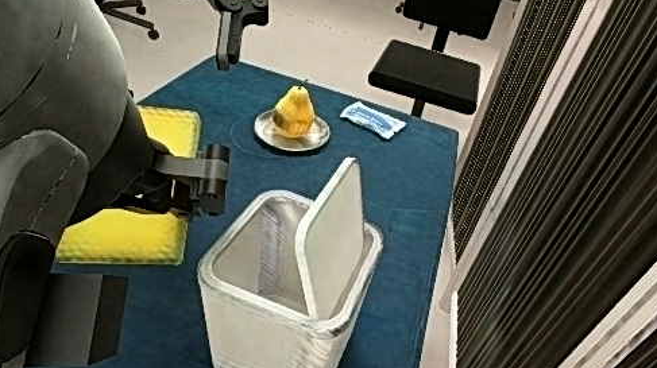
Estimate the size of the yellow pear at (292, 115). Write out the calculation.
True size ≈ 8.6 cm
Edges: (288, 90), (296, 137)
Size in the image = √((296 - 288)² + (137 - 90)²) = 48 px
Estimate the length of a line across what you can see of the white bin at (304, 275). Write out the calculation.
True size ≈ 14.1 cm
Edges: (218, 238), (362, 300)
Size in the image = √((362 - 218)² + (300 - 238)²) = 157 px
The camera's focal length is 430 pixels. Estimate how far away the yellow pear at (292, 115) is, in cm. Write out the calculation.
Distance = focal length · true size / size in the image = 430 · 8.6 / 48 = 77.0 cm
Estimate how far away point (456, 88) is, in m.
1.70
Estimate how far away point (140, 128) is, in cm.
17.4
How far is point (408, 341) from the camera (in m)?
0.54
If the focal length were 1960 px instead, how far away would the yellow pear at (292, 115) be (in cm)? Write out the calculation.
Distance = focal length · true size / size in the image = 1960 · 8.6 / 48 = 351.2 cm
